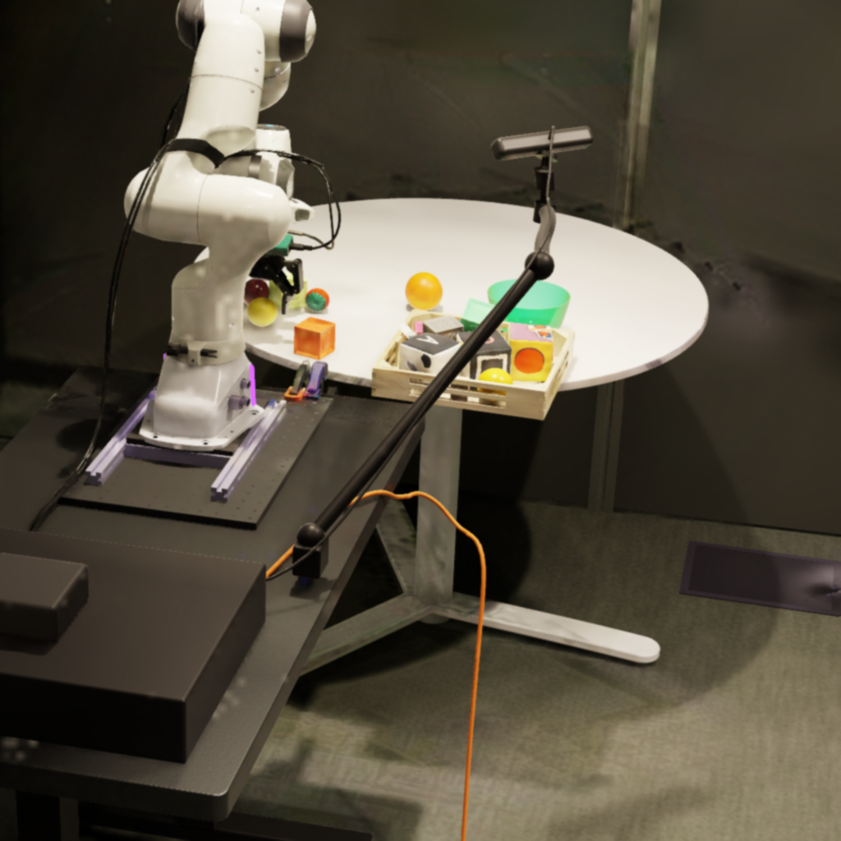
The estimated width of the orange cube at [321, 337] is 0.07 metres.
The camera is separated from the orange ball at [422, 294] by 3.89 metres.
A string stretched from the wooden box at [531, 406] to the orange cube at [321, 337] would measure 0.42 metres.
